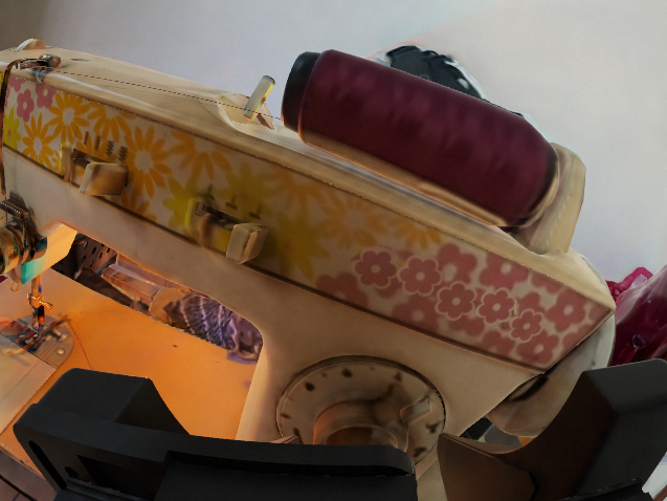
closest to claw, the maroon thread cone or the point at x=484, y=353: the point at x=484, y=353
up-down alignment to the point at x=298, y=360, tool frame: up 3.2 cm
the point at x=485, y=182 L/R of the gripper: right
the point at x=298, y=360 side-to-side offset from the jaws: left 2.9 cm
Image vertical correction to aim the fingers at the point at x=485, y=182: up
